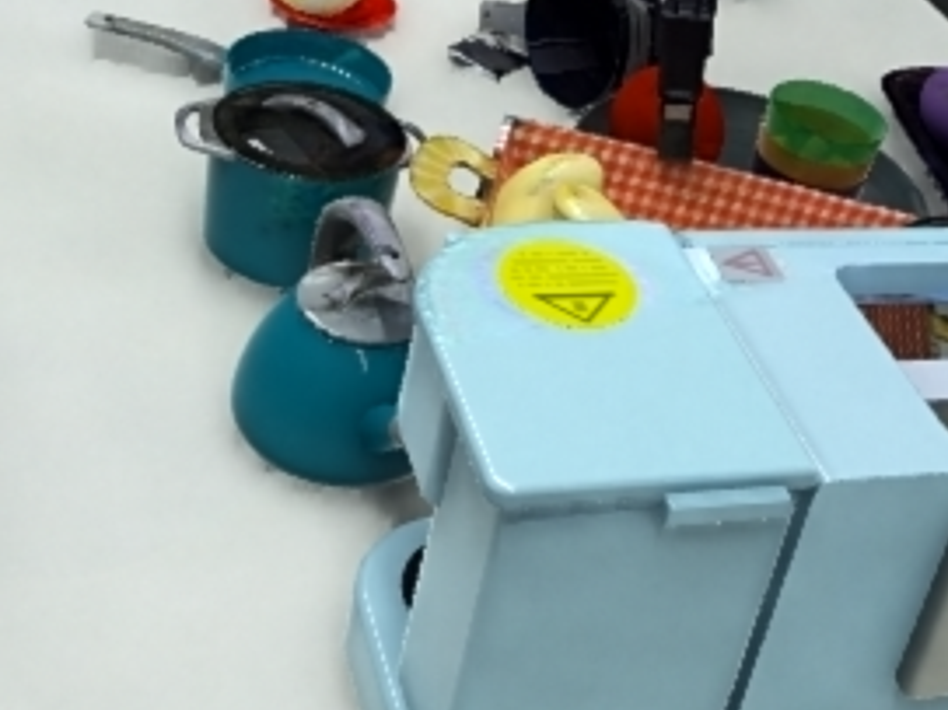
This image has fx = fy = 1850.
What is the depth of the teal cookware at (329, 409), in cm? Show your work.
Physical size ≈ 7.6 cm
Edges: (298, 478), (360, 343)
Size in pixels = √((360 − 298)² + (478 − 343)²) = 149 px
Distance from the camera = focal length × physical size ÷ size in pixels = 1850 × 7.6 ÷ 149 = 94.4 cm
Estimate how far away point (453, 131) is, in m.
1.282
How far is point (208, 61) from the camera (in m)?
1.252
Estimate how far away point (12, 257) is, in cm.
104.3
